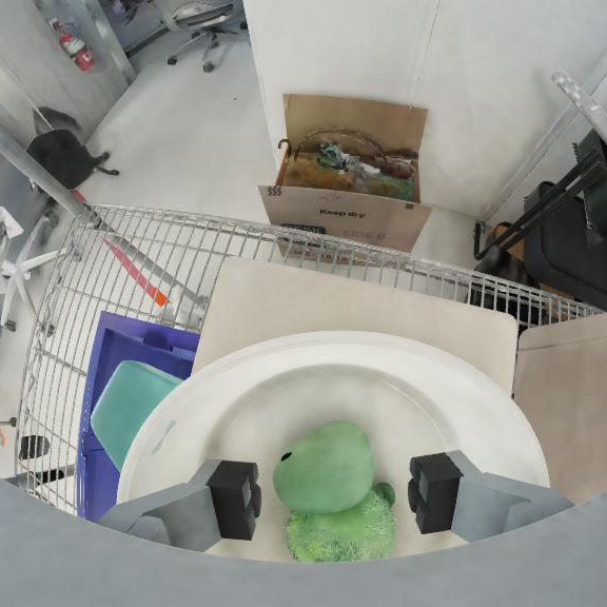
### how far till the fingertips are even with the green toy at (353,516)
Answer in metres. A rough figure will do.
0.01 metres

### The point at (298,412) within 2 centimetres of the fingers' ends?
no

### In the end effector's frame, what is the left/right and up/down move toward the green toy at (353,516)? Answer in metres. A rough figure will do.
right: 0.01 metres and down: 0.02 metres

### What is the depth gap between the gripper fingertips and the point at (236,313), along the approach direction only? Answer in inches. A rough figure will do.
2 inches

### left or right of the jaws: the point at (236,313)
left

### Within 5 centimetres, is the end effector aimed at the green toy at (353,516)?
yes

